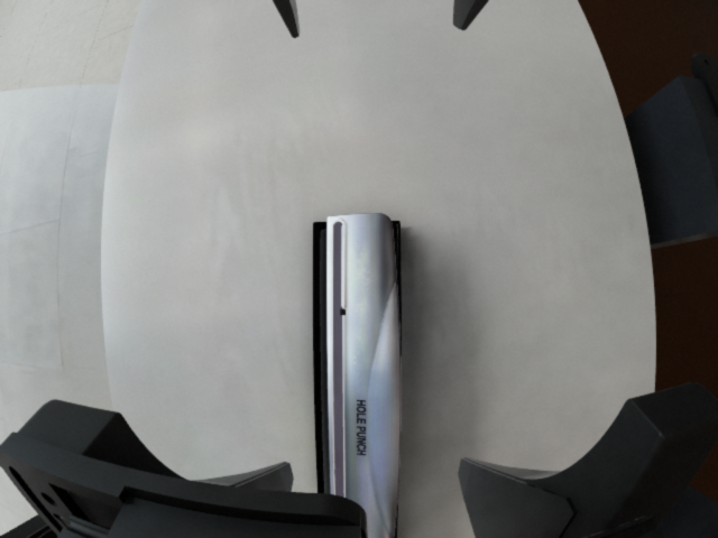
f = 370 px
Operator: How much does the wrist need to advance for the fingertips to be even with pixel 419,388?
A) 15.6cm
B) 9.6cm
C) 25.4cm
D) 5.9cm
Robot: B)
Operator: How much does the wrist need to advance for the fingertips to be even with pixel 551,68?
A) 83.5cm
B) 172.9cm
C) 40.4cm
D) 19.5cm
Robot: D)
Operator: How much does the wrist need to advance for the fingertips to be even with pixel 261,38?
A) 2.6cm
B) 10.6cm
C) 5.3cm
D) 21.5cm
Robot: D)
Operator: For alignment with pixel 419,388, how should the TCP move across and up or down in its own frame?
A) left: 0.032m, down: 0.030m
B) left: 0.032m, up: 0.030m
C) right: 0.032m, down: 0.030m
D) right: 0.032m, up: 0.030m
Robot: C)
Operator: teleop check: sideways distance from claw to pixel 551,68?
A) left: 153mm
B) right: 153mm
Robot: B)
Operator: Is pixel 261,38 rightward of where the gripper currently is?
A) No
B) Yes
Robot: A)
